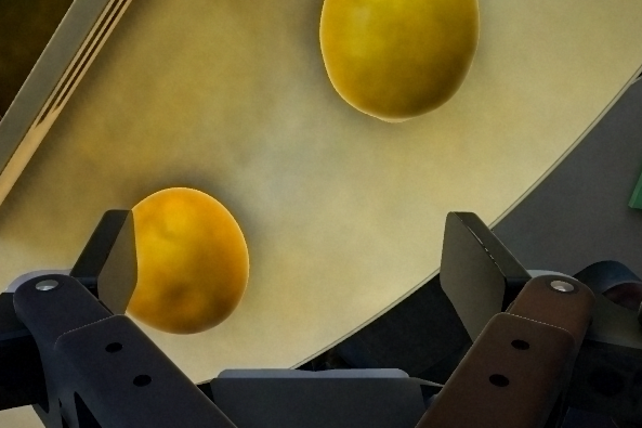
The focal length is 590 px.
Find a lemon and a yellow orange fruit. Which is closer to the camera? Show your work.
Lemon: at (387, 68), depth ~ 18.7 cm
Yellow orange fruit: at (171, 273), depth ~ 21.2 cm
Depths: 18.7 < 21.2
Answer: lemon
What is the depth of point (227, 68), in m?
0.239
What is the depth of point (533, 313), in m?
0.100
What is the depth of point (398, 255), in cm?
27.3
